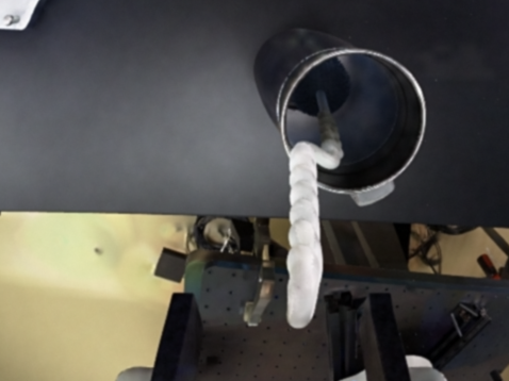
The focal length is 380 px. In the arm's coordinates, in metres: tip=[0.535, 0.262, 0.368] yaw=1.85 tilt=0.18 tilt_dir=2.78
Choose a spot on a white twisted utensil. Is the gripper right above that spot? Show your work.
White twisted utensil: pixel (307, 261)
Spot straight below the gripper: (252, 100)
Error right in the image ≈ 0.009 m
Error up in the image ≈ 0.014 m, ignoring height (the point only appears below the landing spot because of the viewpoint)
Image right, in the arm's axes = (cos(yaw), sin(yaw)) = (cos(1.85), sin(1.85)) = (-0.276, 0.961)
Image up, in the arm's axes = (-sin(yaw), cos(yaw)) = (-0.961, -0.276)
Move = error right * image right + error up * image up = 0.009 * (-0.276, 0.961) + 0.014 * (-0.961, -0.276) = (-0.016, 0.005) m
Goal = tip + move = (0.535, 0.262) + (-0.016, 0.005) = (0.519, 0.267) m
Length of the move = sqrt((-0.016)^2 + 0.005^2) = 0.017 m
Lined up (within 0.02 m)? 0.017 < 0.02, so yes
